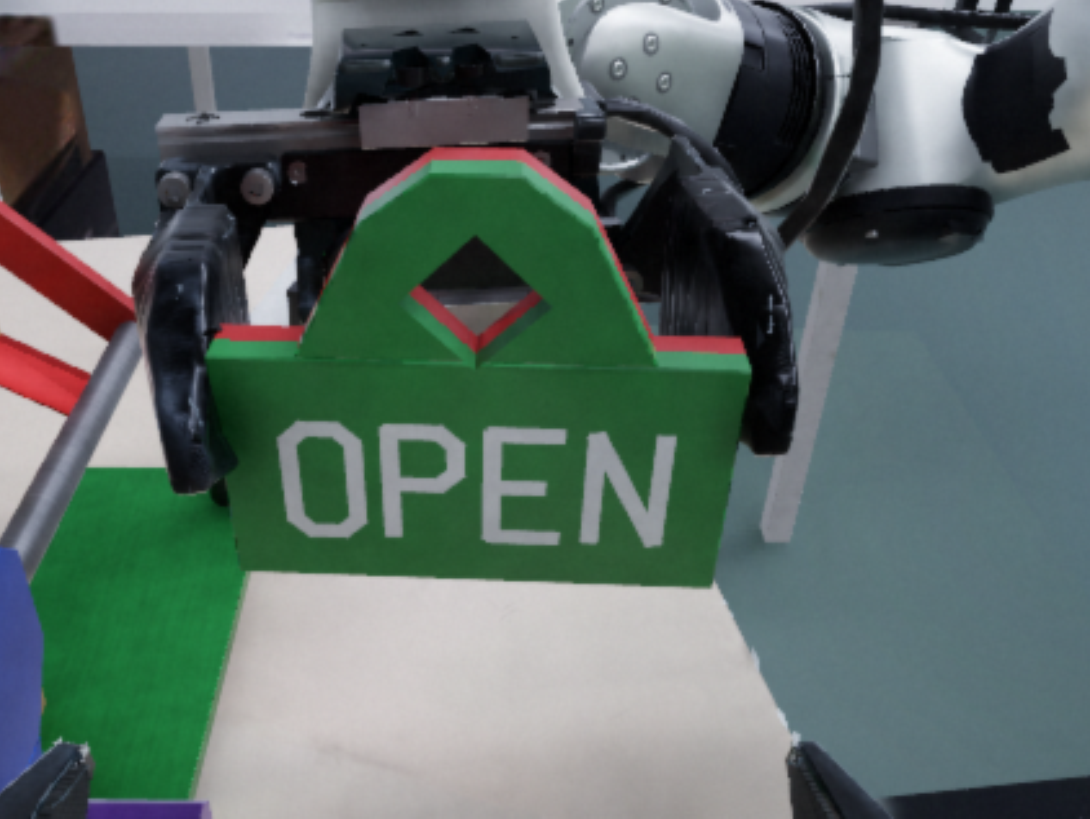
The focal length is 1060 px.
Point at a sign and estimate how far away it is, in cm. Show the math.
Location: (554, 425)
Endpoints: (206, 353), (751, 374)
Span in the image = √((751 - 206)² + (374 - 353)²) = 545 px
True span ≈ 6.6 cm
Distance = focal length · true span / span in the image = 1060 · 6.6 / 545 = 12.8 cm
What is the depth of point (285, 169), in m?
0.19
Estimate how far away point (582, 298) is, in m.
0.12
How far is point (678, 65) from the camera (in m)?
0.29
